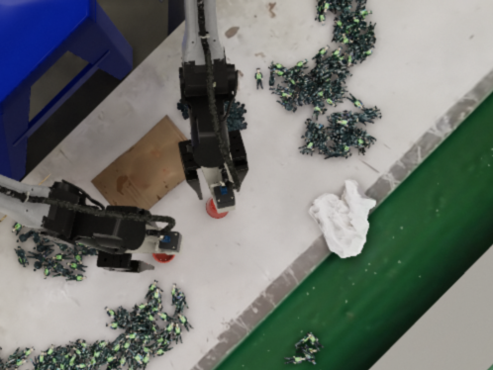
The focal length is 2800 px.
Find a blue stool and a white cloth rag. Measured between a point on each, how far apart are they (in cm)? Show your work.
Blue stool: pixel (0, 72), depth ~ 487.8 cm
White cloth rag: pixel (350, 221), depth ~ 452.6 cm
Gap in the image plane ~ 64.1 cm
Depth gap = 487.8 - 452.6 = 35.2 cm
Total distance = sqrt(gap in the image plane**2 + depth gap**2) = sqrt(64.1**2 + 35.2**2) = 73.1 cm
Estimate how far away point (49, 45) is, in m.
4.88
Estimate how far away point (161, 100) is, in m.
4.58
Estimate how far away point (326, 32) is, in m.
4.60
